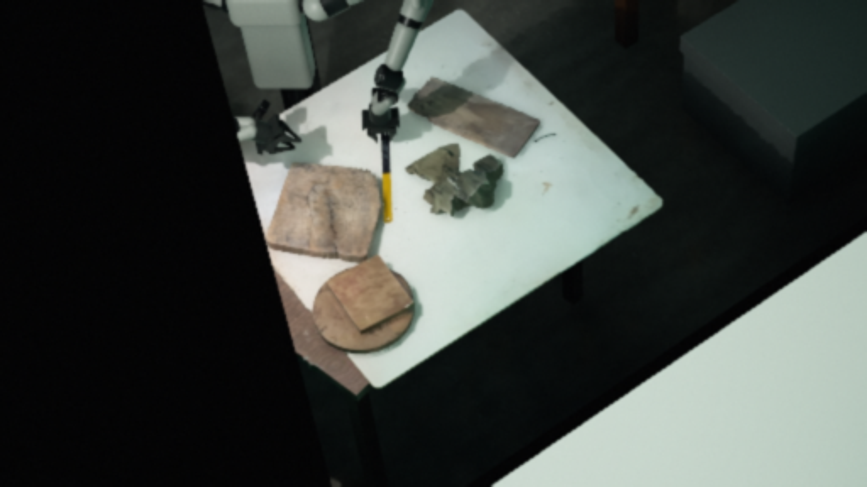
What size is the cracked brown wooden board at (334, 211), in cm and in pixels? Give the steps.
Real size ≈ 28.8 cm
Edge pixels: (278, 204), (380, 218)
Apparent size = √((380 − 278)² + (218 − 204)²) = 103 px
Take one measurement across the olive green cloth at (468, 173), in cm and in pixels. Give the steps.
Real size ≈ 22.9 cm
Edge pixels: (425, 200), (495, 158)
Apparent size = √((495 − 425)² + (200 − 158)²) = 82 px
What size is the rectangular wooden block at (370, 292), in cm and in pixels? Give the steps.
Real size ≈ 16.0 cm
Edge pixels: (344, 310), (395, 277)
Apparent size = √((395 − 344)² + (310 − 277)²) = 61 px
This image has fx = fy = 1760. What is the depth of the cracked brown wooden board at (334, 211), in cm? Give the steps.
Depth = focal length × real size / apparent size = 1760 × 28.8 / 103 = 492.1 cm
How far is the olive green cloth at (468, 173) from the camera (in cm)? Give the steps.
Depth = focal length × real size / apparent size = 1760 × 22.9 / 82 = 491.5 cm
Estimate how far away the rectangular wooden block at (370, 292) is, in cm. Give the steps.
Depth = focal length × real size / apparent size = 1760 × 16.0 / 61 = 461.6 cm
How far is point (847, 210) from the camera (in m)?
5.48
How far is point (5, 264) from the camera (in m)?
3.11
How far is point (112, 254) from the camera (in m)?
3.27
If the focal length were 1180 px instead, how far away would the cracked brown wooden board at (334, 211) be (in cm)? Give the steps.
Depth = focal length × real size / apparent size = 1180 × 28.8 / 103 = 329.9 cm
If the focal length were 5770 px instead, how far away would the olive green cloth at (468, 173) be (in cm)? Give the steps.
Depth = focal length × real size / apparent size = 5770 × 22.9 / 82 = 1611.4 cm
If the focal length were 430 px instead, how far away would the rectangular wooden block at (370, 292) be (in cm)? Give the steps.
Depth = focal length × real size / apparent size = 430 × 16.0 / 61 = 112.8 cm
